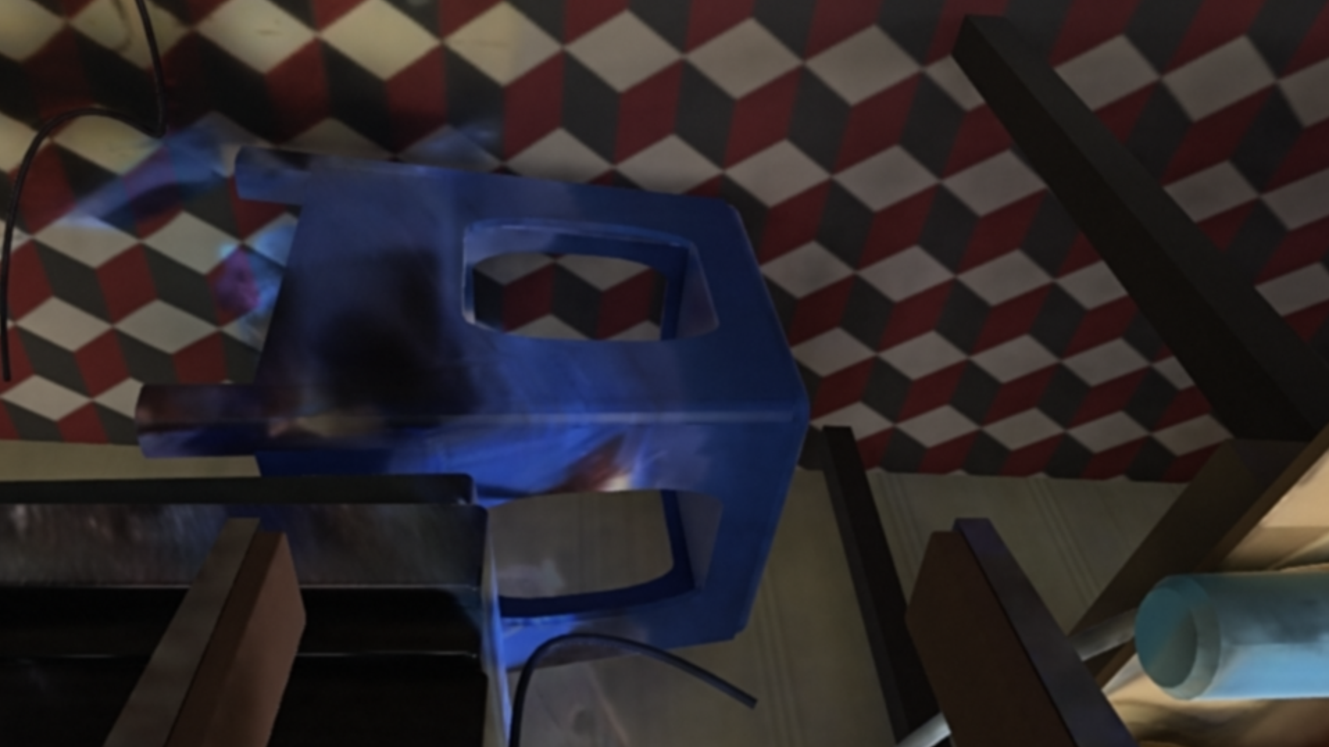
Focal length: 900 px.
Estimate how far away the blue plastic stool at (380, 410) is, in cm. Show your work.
Physical size ≈ 45.2 cm
Opposite edges: (144, 384), (798, 457)
Size in pixels = √((798 − 144)² + (457 − 384)²) = 658 px
Depth = focal length × physical size ÷ size in pixels = 900 × 45.2 ÷ 658 = 61.8 cm
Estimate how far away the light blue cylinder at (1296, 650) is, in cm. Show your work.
Physical size ≈ 3.5 cm
Opposite edges: (1294, 570), (1298, 696)
Size in pixels = √((1298 − 1294)² + (696 − 570)²) = 126 px
Depth = focal length × physical size ÷ size in pixels = 900 × 3.5 ÷ 126 = 25.0 cm
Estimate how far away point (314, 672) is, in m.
0.470
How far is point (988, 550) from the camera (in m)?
0.100
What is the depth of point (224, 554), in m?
0.099
